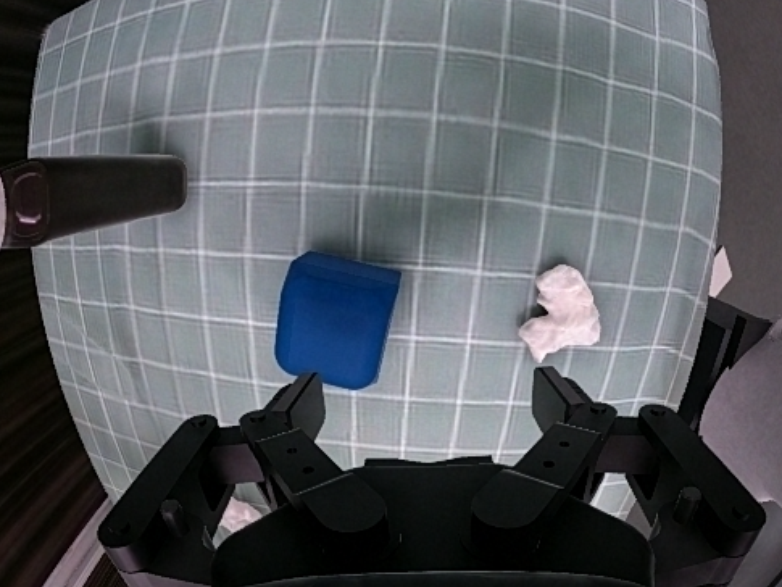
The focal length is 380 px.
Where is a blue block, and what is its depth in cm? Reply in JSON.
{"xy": [345, 326], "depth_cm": 18.7}
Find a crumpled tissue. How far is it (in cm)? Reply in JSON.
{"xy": [571, 303], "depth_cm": 23.2}
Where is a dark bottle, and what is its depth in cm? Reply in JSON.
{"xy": [153, 184], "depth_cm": 17.5}
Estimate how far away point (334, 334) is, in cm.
18.8
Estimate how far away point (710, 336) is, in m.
0.30
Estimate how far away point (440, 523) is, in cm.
6.3
